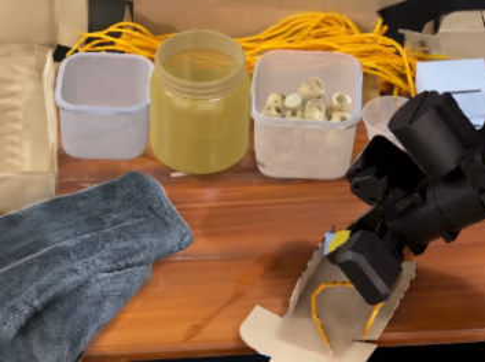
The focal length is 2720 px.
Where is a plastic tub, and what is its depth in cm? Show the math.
Location: (85, 91)
Edge pixels: (99, 158), (106, 52)
Size in the image = √((106 − 99)² + (158 − 52)²) = 106 px
Physical size ≈ 11.5 cm
Distance from the camera = focal length × physical size ÷ size in the image = 2720 × 11.5 ÷ 106 = 295.1 cm
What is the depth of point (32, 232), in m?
2.685
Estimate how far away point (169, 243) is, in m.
2.703
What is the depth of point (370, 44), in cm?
289.1
